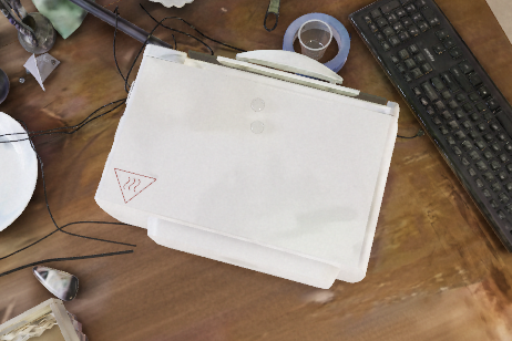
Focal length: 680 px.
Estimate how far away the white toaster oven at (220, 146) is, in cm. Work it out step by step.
Physical size ~ 35.0 cm
Endpoints: (119, 120), (383, 190)
Size in the image = sqrt((383 - 119)**2 + (190 - 120)**2) = 273 px
Depth = focal length * physical size / size in the image = 680 * 35.0 / 273 = 87.2 cm
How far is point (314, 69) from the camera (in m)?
0.906
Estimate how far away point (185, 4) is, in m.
1.159
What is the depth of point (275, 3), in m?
1.116
